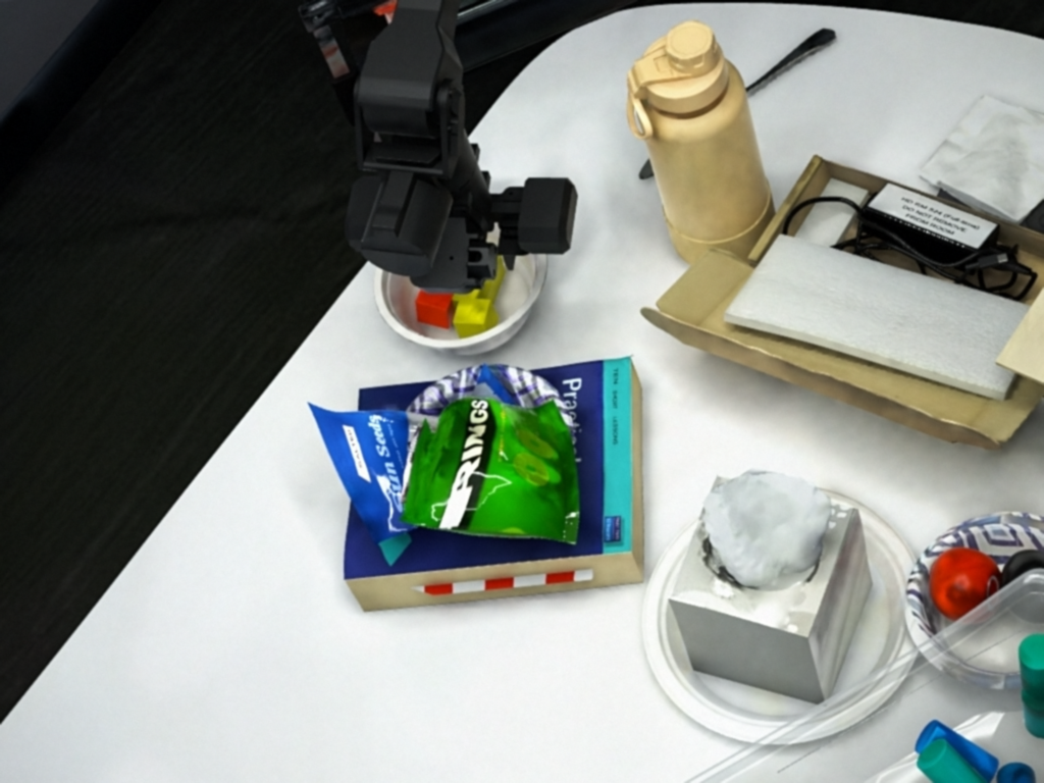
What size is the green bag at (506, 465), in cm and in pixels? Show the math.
Physical span ≈ 13.5 cm
Opposite edges: (408, 457), (576, 472)
Span in the image = sqrt((576 - 408)^2 + (472 - 457)^2) = 169 px
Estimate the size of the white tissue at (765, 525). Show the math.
Physical span ≈ 9.1 cm
Opposite edges: (716, 551), (826, 494)
Span in the image = sqrt((826 - 716)^2 + (551 - 494)^2) = 124 px
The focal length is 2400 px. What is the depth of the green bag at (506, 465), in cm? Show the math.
Distance from the camera = focal length * physical span / span in the image = 2400 * 13.5 / 169 = 191.7 cm
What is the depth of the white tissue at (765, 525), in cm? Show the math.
Distance from the camera = focal length * physical span / span in the image = 2400 * 9.1 / 124 = 176.1 cm
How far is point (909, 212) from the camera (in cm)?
202.9
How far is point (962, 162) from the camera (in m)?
2.089
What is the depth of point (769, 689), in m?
1.875
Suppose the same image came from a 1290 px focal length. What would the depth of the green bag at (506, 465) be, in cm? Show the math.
Distance from the camera = focal length * physical span / span in the image = 1290 * 13.5 / 169 = 103.0 cm
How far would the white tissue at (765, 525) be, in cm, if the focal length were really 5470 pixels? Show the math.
Distance from the camera = focal length * physical span / span in the image = 5470 * 9.1 / 124 = 401.4 cm
